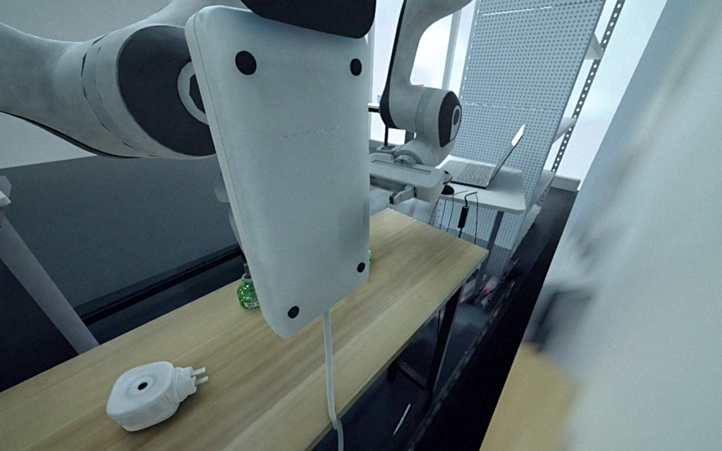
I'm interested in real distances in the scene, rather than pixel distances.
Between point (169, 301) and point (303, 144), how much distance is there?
1.594m

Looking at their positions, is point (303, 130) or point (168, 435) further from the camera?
point (168, 435)

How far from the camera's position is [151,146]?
194 millimetres

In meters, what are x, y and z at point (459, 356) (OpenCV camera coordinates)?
(0.418, 0.556, 1.109)

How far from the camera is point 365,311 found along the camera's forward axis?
43.3 centimetres

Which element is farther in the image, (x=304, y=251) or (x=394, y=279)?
(x=394, y=279)

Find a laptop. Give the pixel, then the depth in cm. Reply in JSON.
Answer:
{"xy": [482, 179], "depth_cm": 104.6}

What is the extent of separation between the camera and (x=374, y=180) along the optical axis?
1.839 feet

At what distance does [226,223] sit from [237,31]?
86.59 inches

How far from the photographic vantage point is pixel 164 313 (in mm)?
1275

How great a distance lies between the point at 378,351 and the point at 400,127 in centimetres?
47.1

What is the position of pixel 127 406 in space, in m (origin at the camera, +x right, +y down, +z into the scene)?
(-0.235, 0.183, 0.263)

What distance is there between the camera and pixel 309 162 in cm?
14.2

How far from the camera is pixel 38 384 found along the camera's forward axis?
12.64 inches

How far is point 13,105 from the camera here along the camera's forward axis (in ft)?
0.638

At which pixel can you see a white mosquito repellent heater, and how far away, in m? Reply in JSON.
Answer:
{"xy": [158, 385], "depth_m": 0.283}

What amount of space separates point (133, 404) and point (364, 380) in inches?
9.70

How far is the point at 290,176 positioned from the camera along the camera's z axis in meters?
0.136

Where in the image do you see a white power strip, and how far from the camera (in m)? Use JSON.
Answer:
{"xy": [310, 107], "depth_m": 0.131}

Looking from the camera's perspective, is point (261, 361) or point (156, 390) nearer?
point (156, 390)

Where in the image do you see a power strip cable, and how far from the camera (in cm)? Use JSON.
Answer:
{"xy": [335, 425], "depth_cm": 30.2}
